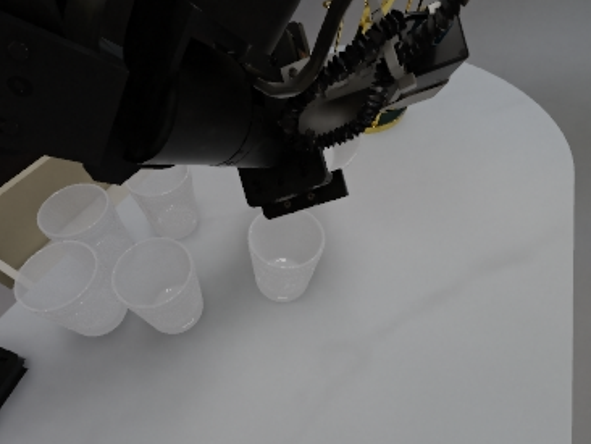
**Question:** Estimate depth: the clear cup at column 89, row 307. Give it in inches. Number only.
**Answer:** 10.3

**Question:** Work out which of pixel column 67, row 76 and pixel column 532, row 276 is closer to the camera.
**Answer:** pixel column 67, row 76

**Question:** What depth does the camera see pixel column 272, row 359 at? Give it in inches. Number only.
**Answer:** 12.8

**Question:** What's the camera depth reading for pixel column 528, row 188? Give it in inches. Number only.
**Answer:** 21.0

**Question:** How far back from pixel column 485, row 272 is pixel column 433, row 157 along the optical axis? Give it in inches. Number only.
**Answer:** 5.3

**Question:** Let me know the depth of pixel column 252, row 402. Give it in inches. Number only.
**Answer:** 11.6

